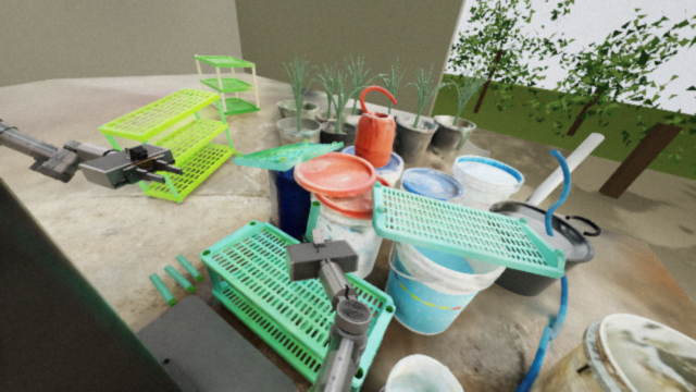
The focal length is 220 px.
Prompt: Distance from camera to the lime green shelf rack at [174, 196]: does it exceed 70 centimeters? Return JSON.
Response: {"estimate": true}

Prompt: What's the length of the vector from the lime green shelf rack at [174, 196] to point [257, 243], in cm? Return JSON.
Response: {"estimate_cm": 74.0}

Prompt: If I drew a straight line from the blue hose at [547, 330] to the green tray at [555, 262], how long would it be, in cm? Return JSON.
Response: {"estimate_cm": 39.7}

Prompt: depth of the blue hose at [547, 330]
In cm, please. Return JSON.
Response: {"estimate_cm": 82.5}

Prompt: Assess if point [257, 243] is at a larger distance from the camera than the red lid at [320, 169]. Return JSON.
Response: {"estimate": false}

Prompt: Which sits in front relative to the camera, the green tray at [555, 262] or point [483, 199]? Return JSON.
Response: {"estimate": "green tray at [555, 262]"}

